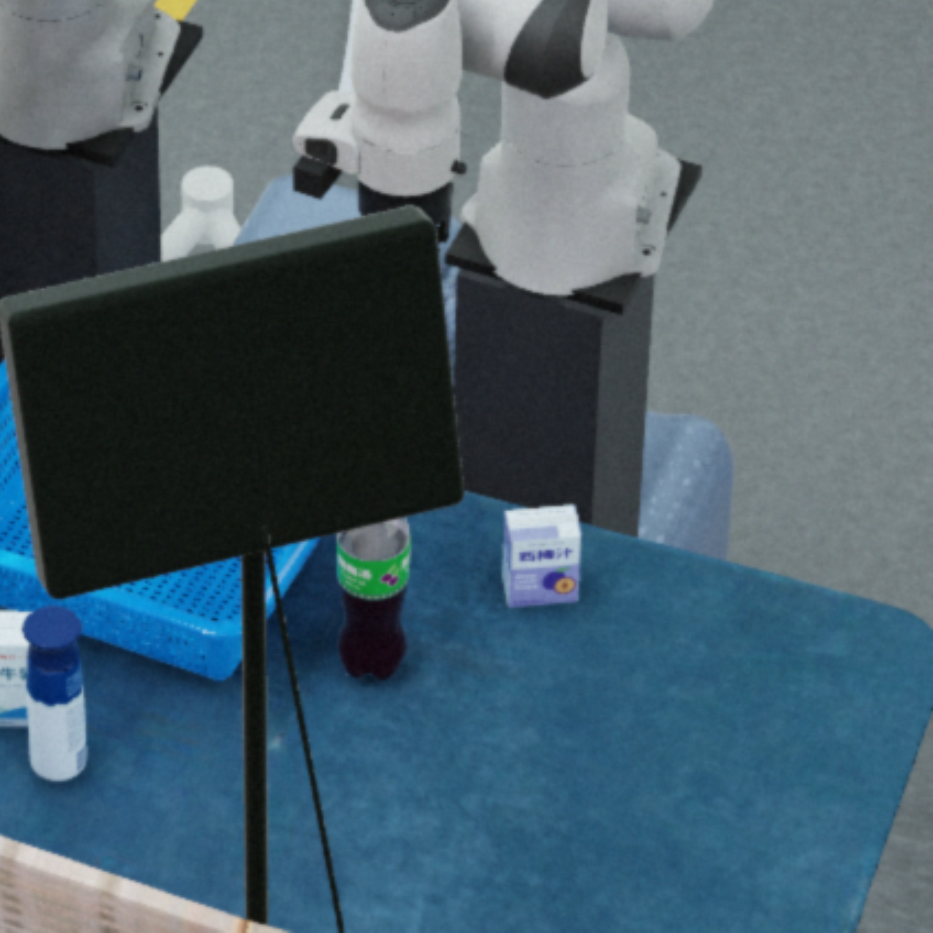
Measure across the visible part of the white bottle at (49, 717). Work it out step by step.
Actual size: about 4.8 cm
Edge pixels: (29, 717), (85, 717)
Size in the image = 85 - 29 = 56 px
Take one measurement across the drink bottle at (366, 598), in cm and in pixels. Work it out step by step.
Actual size: about 5.4 cm
Edge pixels: (341, 598), (404, 598)
Size in the image = 404 - 341 = 63 px
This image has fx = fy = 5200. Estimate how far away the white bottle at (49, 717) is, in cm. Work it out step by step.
Depth = focal length * actual size / size in the image = 5200 * 4.8 / 56 = 445.7 cm
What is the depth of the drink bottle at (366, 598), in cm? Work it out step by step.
Depth = focal length * actual size / size in the image = 5200 * 5.4 / 63 = 445.7 cm
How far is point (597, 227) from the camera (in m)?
4.604
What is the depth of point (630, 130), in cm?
465.0
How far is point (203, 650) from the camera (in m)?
4.490
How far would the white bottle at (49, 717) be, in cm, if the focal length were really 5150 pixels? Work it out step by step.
Depth = focal length * actual size / size in the image = 5150 * 4.8 / 56 = 441.4 cm
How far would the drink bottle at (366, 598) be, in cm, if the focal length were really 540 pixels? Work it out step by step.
Depth = focal length * actual size / size in the image = 540 * 5.4 / 63 = 46.3 cm
